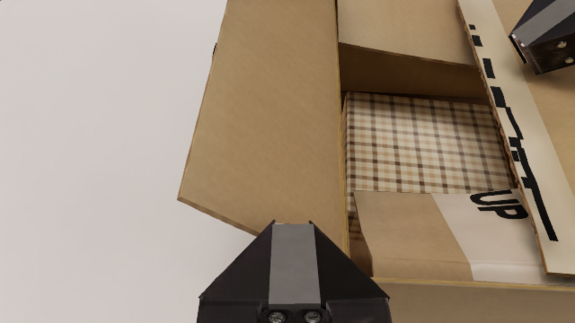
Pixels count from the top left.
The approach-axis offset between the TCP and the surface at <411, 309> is 3.2 cm.
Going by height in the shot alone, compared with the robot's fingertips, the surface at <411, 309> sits lower.
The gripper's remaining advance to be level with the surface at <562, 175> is 7.1 cm.
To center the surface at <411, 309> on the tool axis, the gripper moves 4.7 cm to the right and 4.3 cm down.
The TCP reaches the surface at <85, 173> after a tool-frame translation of 13.3 cm to the left, 5.1 cm down and 17.6 cm forward.
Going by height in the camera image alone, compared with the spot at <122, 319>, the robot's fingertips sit higher.
